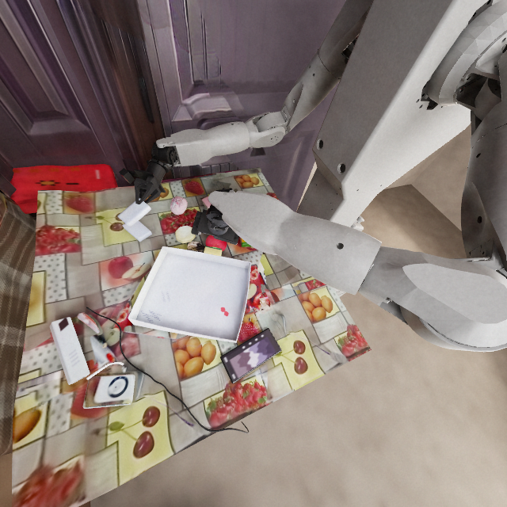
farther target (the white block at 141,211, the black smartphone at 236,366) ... the white block
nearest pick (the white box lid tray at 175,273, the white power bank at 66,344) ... the white power bank
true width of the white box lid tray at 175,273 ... 31 cm
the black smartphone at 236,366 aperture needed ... 7 cm
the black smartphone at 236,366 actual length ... 16 cm
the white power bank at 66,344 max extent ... 15 cm
